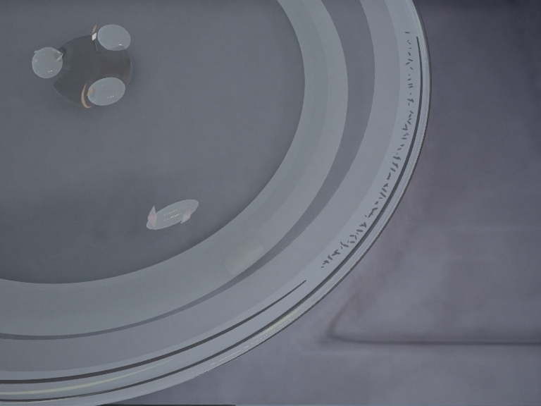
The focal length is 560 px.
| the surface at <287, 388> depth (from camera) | 18.6 centimeters |
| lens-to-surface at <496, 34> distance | 25.8 centimeters |
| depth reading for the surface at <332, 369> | 18.9 centimeters |
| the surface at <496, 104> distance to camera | 24.1 centimeters |
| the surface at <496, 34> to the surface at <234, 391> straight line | 19.6 centimeters |
